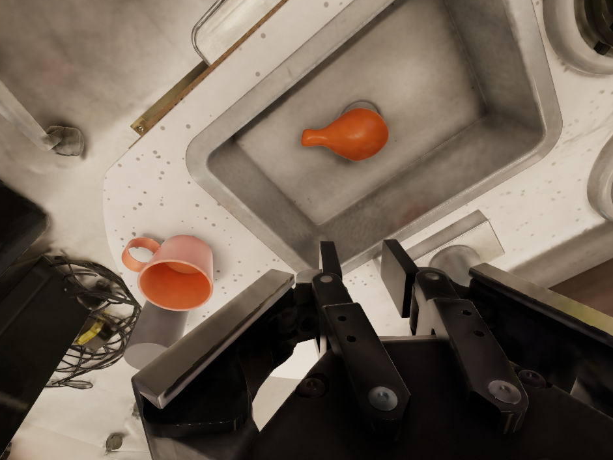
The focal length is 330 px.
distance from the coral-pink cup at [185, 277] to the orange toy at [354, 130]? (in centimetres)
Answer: 20.2cm.
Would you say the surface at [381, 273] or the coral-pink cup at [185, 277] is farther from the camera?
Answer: The coral-pink cup at [185, 277].
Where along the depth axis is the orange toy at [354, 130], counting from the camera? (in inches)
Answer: 11.3in.
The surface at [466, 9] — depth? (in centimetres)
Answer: 24.1cm.
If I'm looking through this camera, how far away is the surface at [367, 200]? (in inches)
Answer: 13.8in.
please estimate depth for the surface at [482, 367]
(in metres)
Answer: 0.074m.
